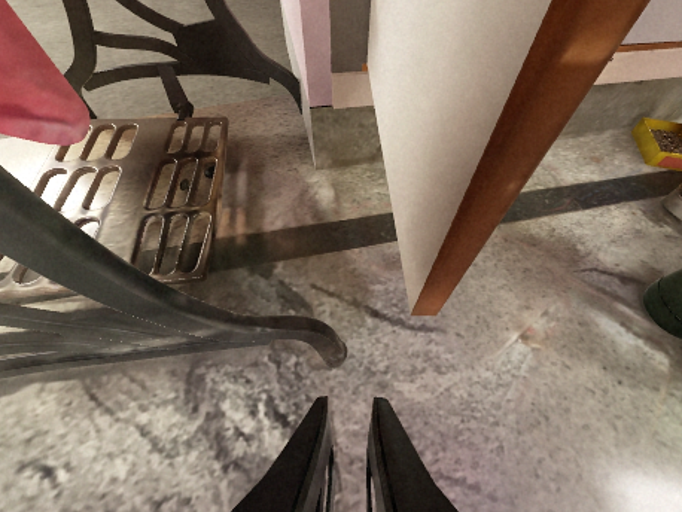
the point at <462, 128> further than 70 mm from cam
Yes
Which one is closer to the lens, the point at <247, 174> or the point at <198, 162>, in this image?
point at <198, 162>
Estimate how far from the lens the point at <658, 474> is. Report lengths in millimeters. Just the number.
271
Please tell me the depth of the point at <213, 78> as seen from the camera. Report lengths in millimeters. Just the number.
672
